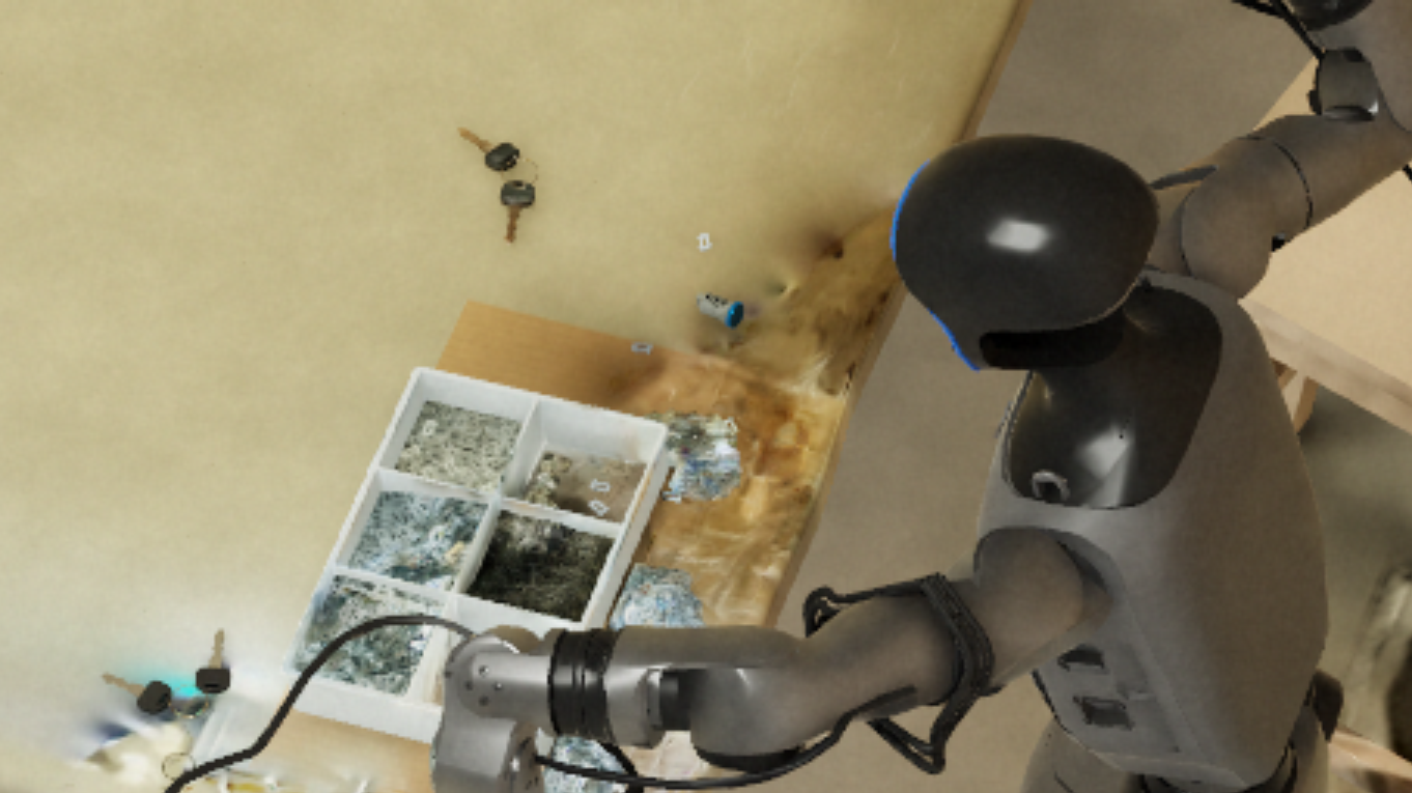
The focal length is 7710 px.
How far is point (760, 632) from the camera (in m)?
4.179
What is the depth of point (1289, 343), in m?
5.125
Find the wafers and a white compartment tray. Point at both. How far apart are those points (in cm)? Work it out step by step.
Wafers: pixel (412, 558), depth ≈ 456.1 cm
White compartment tray: pixel (595, 433), depth ≈ 460.9 cm
Gap across the image ≈ 13.4 cm
Depth gap = 460.9 - 456.1 = 4.8 cm
Straight-line distance = √(gap across the image² + depth gap²) = √(13.4² + 4.8²) = 14.2 cm
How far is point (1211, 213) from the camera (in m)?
4.383
